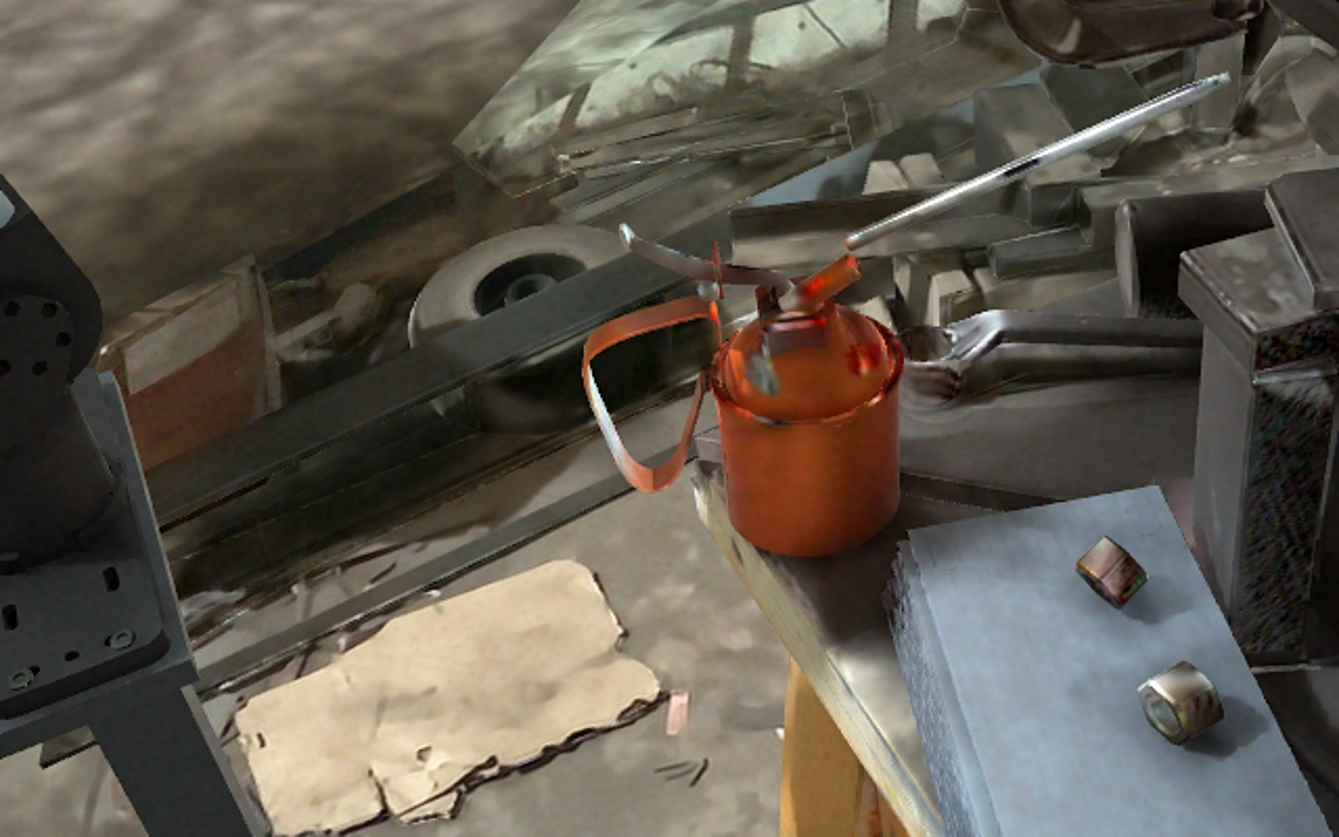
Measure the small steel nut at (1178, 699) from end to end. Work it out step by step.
Physical size ~ 2.2 cm
Opposite edges: (1161, 671), (1199, 734)
Size in pixels = sqrt((1199 - 1161)**2 + (734 - 671)**2) = 74 px
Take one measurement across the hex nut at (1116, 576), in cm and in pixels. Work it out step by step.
Physical size ~ 2.2 cm
Opposite edges: (1088, 548), (1135, 596)
Size in pixels = sqrt((1135 - 1088)**2 + (596 - 548)**2) = 67 px
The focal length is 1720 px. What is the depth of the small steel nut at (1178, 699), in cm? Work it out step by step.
Distance = focal length * physical size / size in pixels = 1720 * 2.2 / 74 = 51.1 cm
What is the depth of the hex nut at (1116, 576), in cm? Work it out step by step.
Distance = focal length * physical size / size in pixels = 1720 * 2.2 / 67 = 56.5 cm
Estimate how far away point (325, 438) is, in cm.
179.3
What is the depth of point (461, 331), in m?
1.89
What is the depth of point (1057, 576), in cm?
59.8
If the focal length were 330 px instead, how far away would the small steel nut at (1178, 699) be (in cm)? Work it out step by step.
Distance = focal length * physical size / size in pixels = 330 * 2.2 / 74 = 9.8 cm
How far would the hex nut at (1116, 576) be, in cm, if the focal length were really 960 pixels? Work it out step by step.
Distance = focal length * physical size / size in pixels = 960 * 2.2 / 67 = 31.5 cm
